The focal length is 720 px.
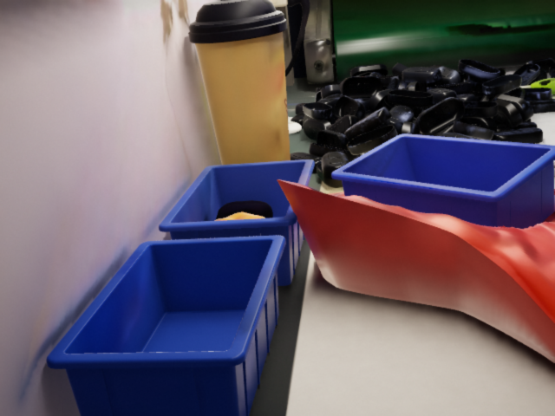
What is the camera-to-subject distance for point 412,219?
0.434 meters

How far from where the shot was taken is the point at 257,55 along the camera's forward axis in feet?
2.100

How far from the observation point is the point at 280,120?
0.675 meters

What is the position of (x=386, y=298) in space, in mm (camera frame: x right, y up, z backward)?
(73, -61, -486)

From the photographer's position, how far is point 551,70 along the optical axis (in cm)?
112.9

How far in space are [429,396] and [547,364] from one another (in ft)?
0.232

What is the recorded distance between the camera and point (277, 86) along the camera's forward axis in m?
0.662

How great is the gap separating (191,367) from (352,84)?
0.663 m

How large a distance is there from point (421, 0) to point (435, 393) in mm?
1175

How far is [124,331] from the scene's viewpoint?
0.426m

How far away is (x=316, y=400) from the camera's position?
0.384 metres

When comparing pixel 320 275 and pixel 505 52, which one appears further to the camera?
pixel 505 52

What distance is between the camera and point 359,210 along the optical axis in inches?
17.82

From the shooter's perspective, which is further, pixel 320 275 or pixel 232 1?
pixel 232 1

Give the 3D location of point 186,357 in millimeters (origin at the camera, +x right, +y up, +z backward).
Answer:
(-43, -70, -336)

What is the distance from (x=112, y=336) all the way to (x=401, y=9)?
1.104 m

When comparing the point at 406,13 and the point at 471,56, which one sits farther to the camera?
the point at 406,13
